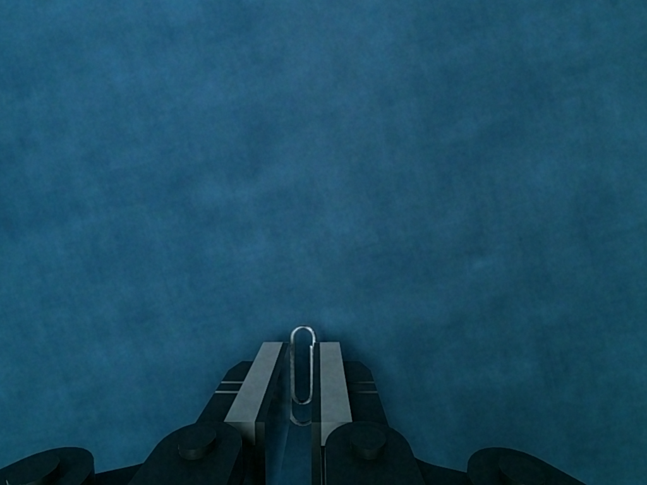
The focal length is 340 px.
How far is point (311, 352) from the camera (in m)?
0.092
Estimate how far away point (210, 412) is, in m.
0.065
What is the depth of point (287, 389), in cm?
8.6
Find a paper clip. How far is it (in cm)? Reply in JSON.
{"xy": [292, 391], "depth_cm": 9.3}
